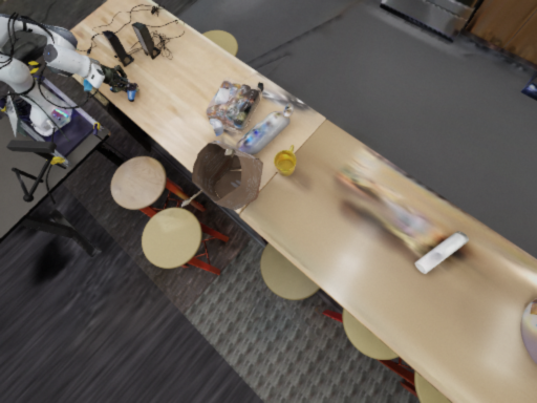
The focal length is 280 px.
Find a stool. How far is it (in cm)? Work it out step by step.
Position in the image: (137, 184)
Edges: (124, 207), (165, 172)
Size in the image = √((165 − 124)² + (207 − 172)²) = 54 px
Physical size ≈ 30.0 cm
Distance = focal length × physical size / size in the image = 280 × 30.0 / 54 = 155.6 cm
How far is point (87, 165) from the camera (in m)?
2.44
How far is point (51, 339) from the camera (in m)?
2.02
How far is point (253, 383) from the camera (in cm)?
182.4
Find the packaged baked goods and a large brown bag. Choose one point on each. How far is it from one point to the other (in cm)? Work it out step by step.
Packaged baked goods: at (236, 109), depth ≈ 122.2 cm
Large brown bag: at (237, 184), depth ≈ 121.4 cm
Difference across the image ≈ 33.1 cm
Depth difference = 122.2 − 121.4 = 0.8 cm
Total distance = √(difference across the image² + depth difference²) = √(33.1² + 0.8²) = 33.1 cm
